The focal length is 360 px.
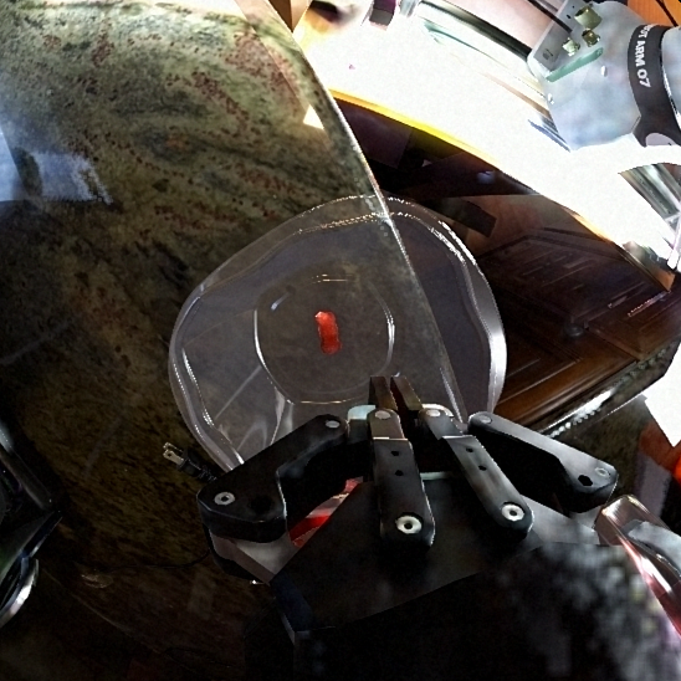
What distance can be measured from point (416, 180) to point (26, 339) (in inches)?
30.51

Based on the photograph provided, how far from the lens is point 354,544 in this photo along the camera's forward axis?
69 millimetres

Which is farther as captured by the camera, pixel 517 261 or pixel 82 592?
pixel 517 261

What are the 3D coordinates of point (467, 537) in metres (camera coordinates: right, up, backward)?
(0.030, -0.044, -0.069)

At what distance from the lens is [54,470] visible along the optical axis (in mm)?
275

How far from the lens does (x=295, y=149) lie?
0.692 feet

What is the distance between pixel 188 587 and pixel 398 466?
0.433 m

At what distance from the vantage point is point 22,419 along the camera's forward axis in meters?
0.253

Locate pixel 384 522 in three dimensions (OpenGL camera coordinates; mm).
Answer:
(10, -38, -68)

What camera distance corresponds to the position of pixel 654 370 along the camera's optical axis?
0.993 feet

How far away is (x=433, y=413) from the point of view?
0.125 m

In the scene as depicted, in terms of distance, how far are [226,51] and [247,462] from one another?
25.5 centimetres

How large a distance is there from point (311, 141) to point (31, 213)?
22.6cm

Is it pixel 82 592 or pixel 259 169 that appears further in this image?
pixel 82 592

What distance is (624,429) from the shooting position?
31.8 centimetres

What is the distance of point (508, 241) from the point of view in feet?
3.257

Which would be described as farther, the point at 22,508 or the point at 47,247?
the point at 22,508
